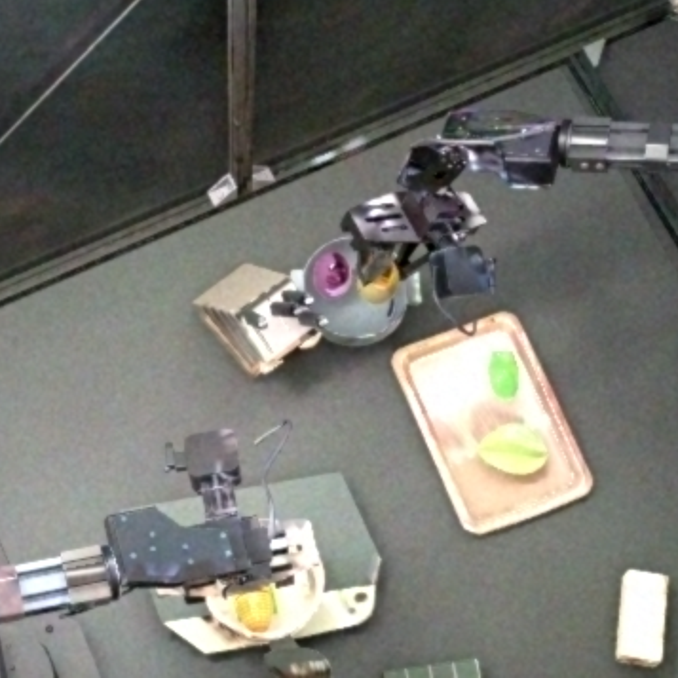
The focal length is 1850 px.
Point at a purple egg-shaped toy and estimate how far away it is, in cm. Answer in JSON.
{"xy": [337, 276], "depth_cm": 199.5}
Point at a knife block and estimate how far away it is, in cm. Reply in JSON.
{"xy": [225, 320], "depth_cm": 196.2}
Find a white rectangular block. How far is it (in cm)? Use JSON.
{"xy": [635, 640], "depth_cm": 188.4}
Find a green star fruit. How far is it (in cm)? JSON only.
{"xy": [508, 452], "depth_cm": 195.8}
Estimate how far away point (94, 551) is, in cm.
152.5
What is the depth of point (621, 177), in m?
2.11
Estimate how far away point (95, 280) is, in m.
2.08
